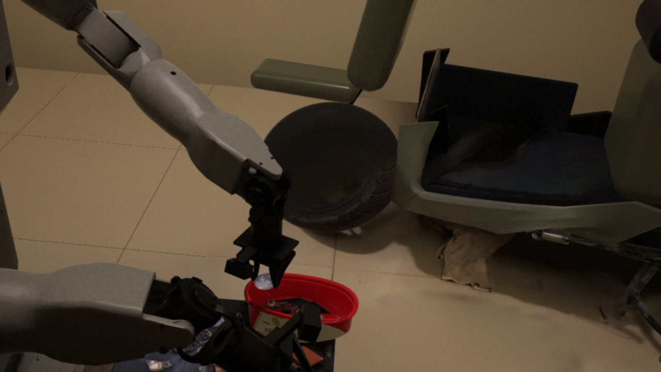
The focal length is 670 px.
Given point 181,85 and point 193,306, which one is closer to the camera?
point 193,306

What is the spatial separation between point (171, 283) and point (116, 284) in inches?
2.45

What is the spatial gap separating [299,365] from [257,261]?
0.20 metres

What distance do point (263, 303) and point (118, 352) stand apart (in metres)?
0.60

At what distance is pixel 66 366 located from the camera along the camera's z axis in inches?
49.00

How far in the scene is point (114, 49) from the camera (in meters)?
1.25

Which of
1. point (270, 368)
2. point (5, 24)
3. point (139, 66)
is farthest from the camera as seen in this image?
point (139, 66)

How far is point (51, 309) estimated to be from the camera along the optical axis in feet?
2.45

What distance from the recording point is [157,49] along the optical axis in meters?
1.27

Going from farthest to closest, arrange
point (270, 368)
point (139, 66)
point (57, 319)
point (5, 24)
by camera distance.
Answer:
point (139, 66) > point (5, 24) > point (270, 368) > point (57, 319)

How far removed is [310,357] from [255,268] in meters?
0.20

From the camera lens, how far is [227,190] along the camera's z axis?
1.19 m

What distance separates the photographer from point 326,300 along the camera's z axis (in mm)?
1366

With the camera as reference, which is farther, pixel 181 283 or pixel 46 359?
pixel 46 359

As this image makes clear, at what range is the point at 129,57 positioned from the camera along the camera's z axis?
1.25m

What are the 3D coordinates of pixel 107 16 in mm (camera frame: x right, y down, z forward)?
(-421, -319, 1269)

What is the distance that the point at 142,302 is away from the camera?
2.520 feet

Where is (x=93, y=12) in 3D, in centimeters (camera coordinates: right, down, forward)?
(-44.1, -32.3, 124.8)

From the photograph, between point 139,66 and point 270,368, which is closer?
point 270,368

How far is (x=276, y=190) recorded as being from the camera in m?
1.15

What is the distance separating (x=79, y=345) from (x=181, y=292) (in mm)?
127

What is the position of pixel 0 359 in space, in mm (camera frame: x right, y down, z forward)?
(-554, 292, 1128)

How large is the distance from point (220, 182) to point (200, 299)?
1.390ft
